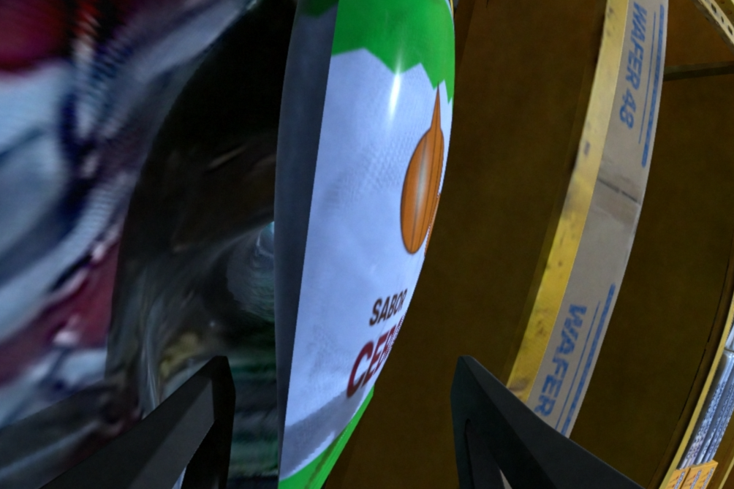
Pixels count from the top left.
Q1. What is the Euclidean distance from the gripper fingertips to the snack bag at (390, 180)? Give it in cm.
A1. roughly 4.7 cm

Q2. What's the sideways correction so the jaws line up with the point at (534, 411)? Give it in cm.
A2. right 15.3 cm

Q3. Is the point at (409, 482) within a radius of 20 cm around the gripper fingertips?
A3. no

Q4. Would the gripper have to move left or right to meet the point at (560, 74)?
A4. right

Q5. If the gripper moves 15 cm in the direction it points, is it still short of the point at (560, 74), or not?
A5. yes

Q6. How far to go forward till I'm level with the point at (534, 411)? Give it in cm.
A6. roughly 13.6 cm

